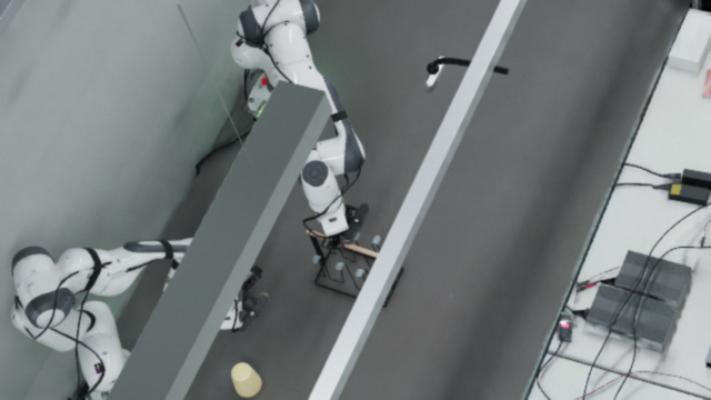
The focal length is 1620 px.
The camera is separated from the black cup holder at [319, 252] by 4.55 m.
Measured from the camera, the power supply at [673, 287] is 4.29 m away.
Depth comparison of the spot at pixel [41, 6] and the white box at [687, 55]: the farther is the white box at [687, 55].
